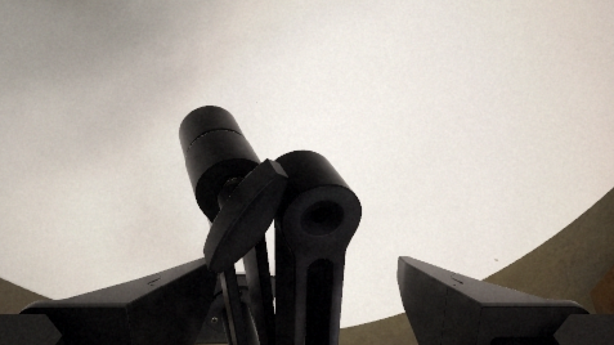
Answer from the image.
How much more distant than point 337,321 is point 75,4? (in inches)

6in

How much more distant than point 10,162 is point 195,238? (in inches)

3in

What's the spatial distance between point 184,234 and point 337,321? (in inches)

11in

